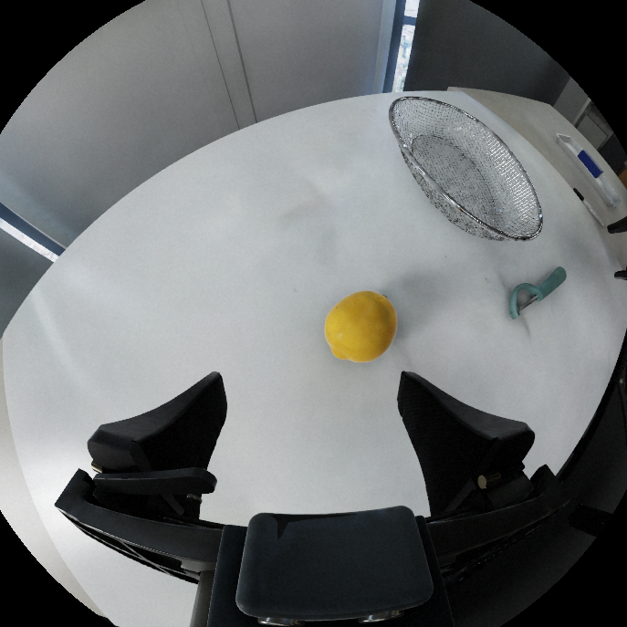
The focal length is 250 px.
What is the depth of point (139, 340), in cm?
24.9
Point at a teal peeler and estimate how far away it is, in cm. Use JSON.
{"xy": [559, 276], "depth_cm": 22.0}
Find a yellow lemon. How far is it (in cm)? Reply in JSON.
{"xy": [345, 333], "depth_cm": 18.5}
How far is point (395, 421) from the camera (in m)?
0.214
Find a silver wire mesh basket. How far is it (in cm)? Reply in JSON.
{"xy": [425, 175], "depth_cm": 20.6}
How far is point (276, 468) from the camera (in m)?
0.208
